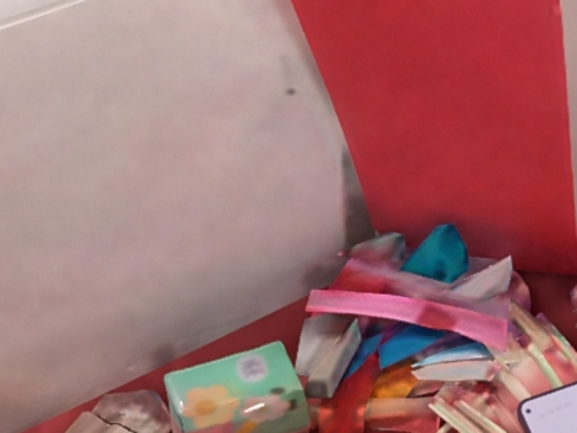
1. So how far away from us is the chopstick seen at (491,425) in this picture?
I'd estimate 97.8 centimeters.
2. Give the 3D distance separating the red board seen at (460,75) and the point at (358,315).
Looks like 27.6 centimeters.
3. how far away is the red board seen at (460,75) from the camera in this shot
I'd say 84.6 centimeters.
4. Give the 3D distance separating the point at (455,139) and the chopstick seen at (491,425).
Somewhere around 20.1 centimeters.
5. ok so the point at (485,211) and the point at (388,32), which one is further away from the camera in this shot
The point at (485,211), I'd say.
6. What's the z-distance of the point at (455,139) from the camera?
Depth: 92.8 centimeters.
